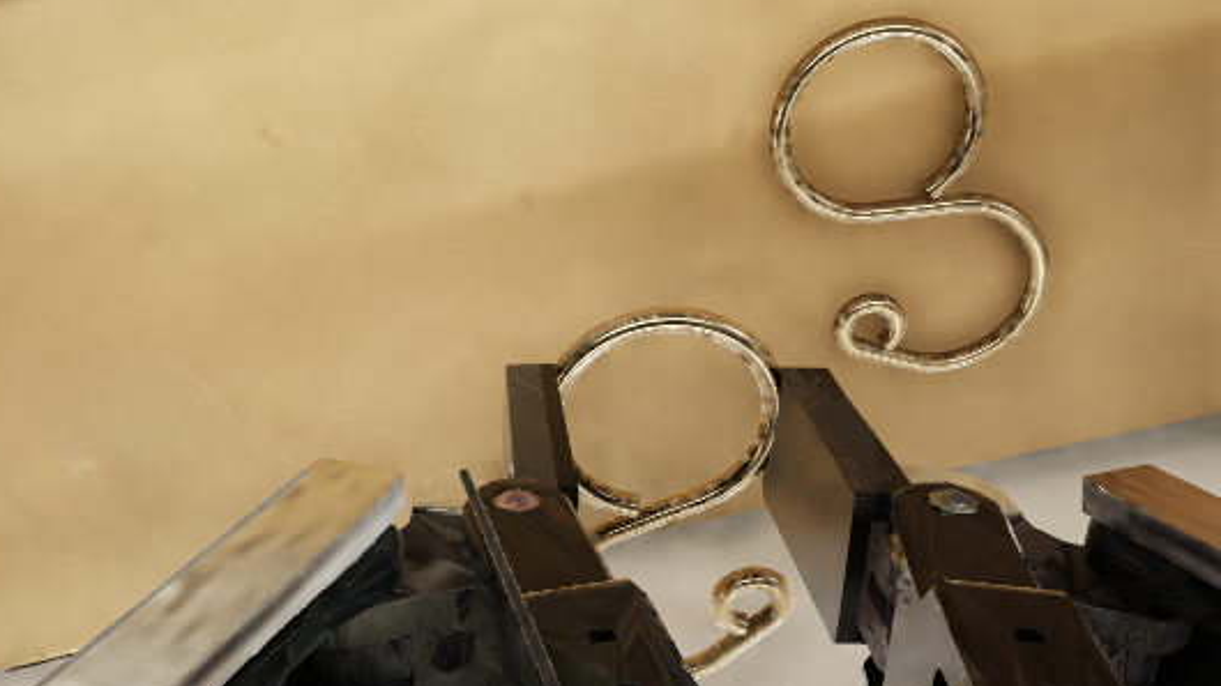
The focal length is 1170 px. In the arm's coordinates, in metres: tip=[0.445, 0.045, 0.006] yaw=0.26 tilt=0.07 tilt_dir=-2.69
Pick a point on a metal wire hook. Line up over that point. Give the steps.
Metal wire hook: at (784, 97)
Spot straight below the gripper: (635, 306)
Gap right in the image: about 0.021 m
Gap up in the image: about 0.040 m
Image right, in the arm's axes = (cos(yaw), sin(yaw)) = (cos(0.26), sin(0.26)) = (0.966, 0.257)
Image up, in the arm's axes = (-sin(yaw), cos(yaw)) = (-0.257, 0.966)
Move = gap right * image right + gap up * image up = 0.021 * (0.966, 0.257) + 0.040 * (-0.257, 0.966) = (0.010, 0.044) m
Target = tip + move = (0.445, 0.045) + (0.010, 0.044) = (0.455, 0.089) m
Distance to move = sqrt(0.010^2 + 0.044^2) = 0.045 m
Lined up to begin with (within 0.02 m)? 0.045 >= 0.02, so no
